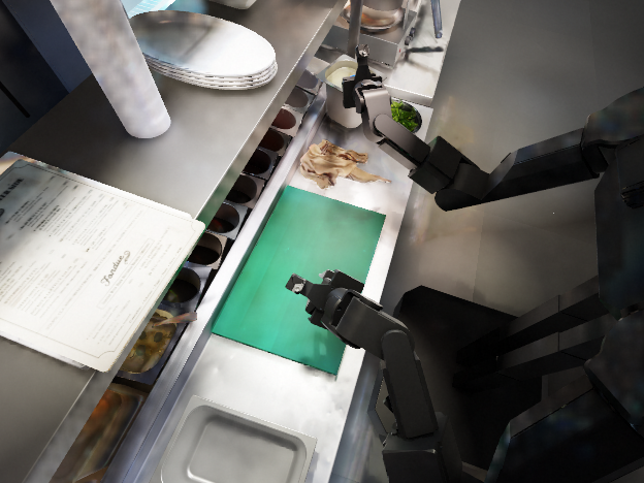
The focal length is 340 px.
(1) What is the depth separation between the menu at [13, 249] and the steel pan at [240, 465], the farther of the two?
Solution: 24.3 cm
(2) Please tell me the depth of the oval plate at [195, 54] as seen from the camera.
Solution: 60.2 cm
(3) Could you figure out which of point [54, 405] and point [500, 398] is farther away?
Solution: Point [500, 398]
(4) i need the depth for point [614, 200]
Solution: 47.6 cm
(5) How far does the camera sit from point [130, 195]?
Solution: 46.4 cm
